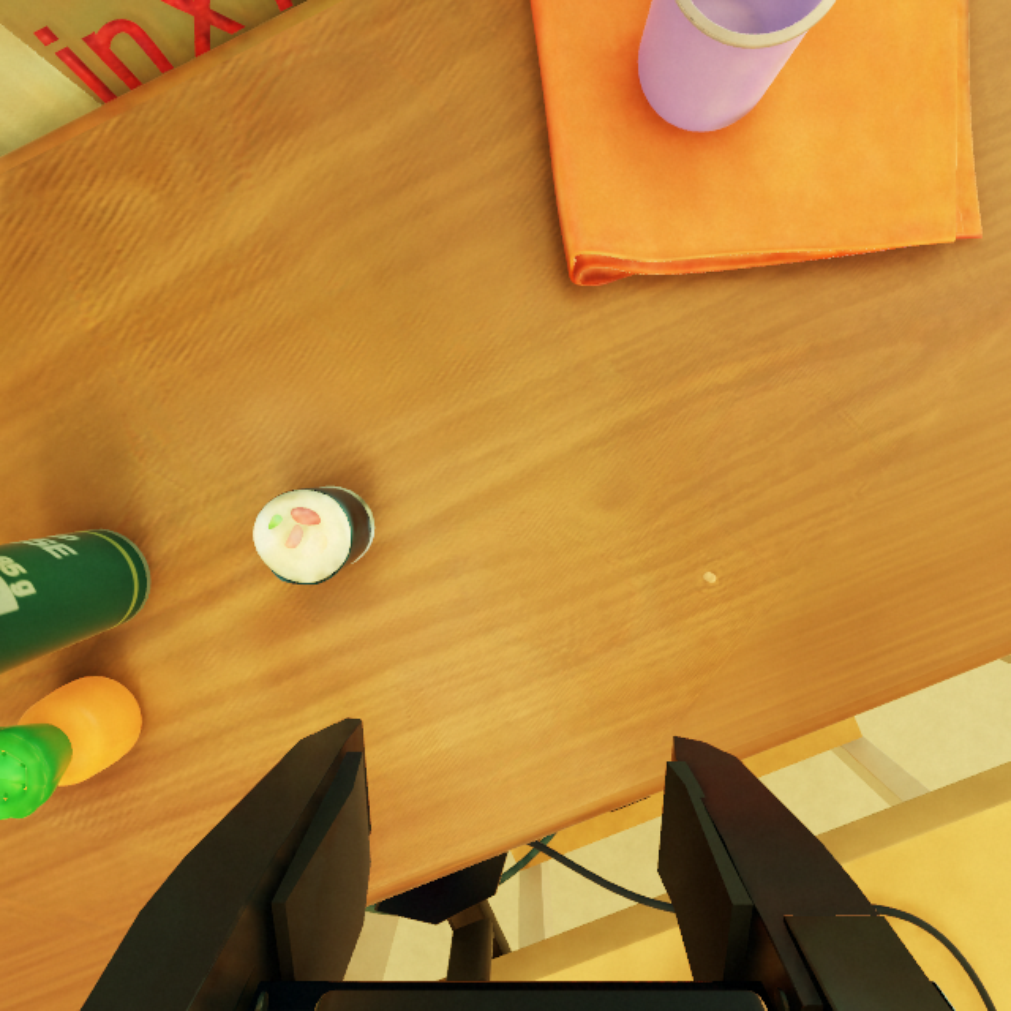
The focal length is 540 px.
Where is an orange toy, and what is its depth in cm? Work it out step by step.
Position in the image: (101, 729)
Endpoints: (60, 687), (111, 764)
Apparent size = sqrt((111 - 60)^2 + (764 - 687)^2) = 92 px
True size ≈ 3.6 cm
Distance = focal length * true size / apparent size = 540 * 3.6 / 92 = 21.1 cm
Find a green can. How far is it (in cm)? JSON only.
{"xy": [37, 583], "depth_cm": 16.6}
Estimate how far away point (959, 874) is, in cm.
22.5
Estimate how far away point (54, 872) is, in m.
0.23
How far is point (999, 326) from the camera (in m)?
0.20
